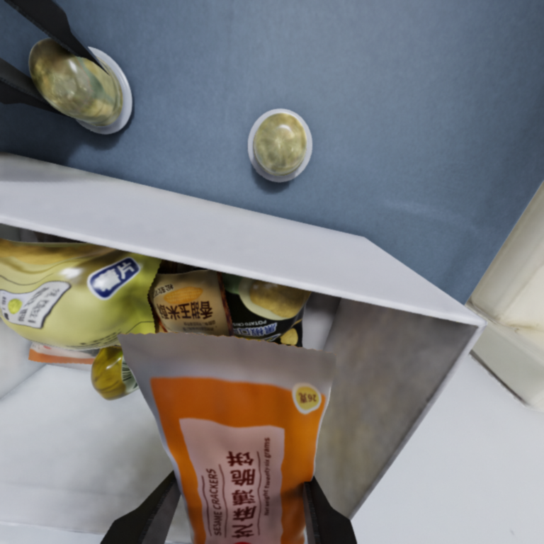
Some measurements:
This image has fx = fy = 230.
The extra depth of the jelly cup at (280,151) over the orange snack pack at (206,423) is 0.06 m.
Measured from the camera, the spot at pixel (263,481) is 0.10 m away.
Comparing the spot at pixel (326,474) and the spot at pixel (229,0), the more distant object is the spot at pixel (326,474).
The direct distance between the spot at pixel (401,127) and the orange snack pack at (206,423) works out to 0.21 m.
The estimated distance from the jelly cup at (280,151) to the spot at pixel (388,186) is 0.10 m.
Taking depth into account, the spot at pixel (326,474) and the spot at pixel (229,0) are 0.33 m apart.
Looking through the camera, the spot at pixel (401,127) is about 0.17 m away.
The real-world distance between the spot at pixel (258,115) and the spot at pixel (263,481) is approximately 0.21 m.
